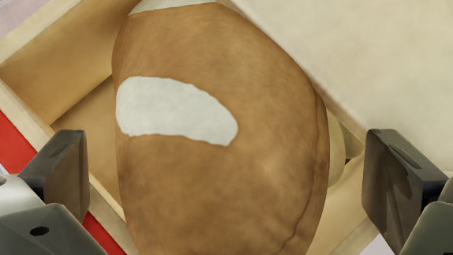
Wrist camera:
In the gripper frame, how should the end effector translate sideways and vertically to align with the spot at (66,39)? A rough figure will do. Aligning the claw with the spot at (66,39) in the tool frame takes 5 centimeters left and 3 centimeters up.
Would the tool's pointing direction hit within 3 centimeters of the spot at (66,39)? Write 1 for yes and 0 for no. 0
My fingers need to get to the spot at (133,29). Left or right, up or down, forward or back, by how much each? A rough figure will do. Roughly 3 centimeters left, 3 centimeters up and 3 centimeters forward.
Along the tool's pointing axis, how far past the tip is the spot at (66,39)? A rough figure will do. 3 centimeters forward.
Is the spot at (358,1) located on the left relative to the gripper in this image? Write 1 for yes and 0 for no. 0
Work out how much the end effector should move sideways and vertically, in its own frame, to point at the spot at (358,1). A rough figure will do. In the end effector's frame, pointing the fingers straight at the spot at (358,1) calls for a shift of 4 centimeters right and 4 centimeters up.
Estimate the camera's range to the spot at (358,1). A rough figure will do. 15 centimeters.
